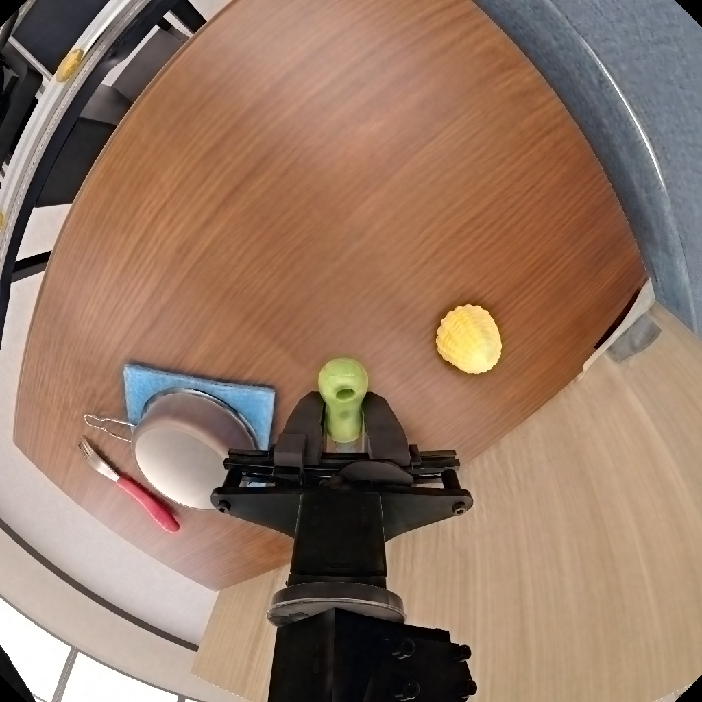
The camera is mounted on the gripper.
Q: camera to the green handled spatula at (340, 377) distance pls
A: Around 14.1 centimeters.
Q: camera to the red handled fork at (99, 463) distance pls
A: Around 23.1 centimeters.
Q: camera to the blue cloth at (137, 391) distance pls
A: Around 19.9 centimeters.
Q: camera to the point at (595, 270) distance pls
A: Around 17.2 centimeters.
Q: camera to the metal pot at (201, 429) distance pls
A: Around 17.7 centimeters.
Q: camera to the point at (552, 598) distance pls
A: Around 11.3 centimeters.
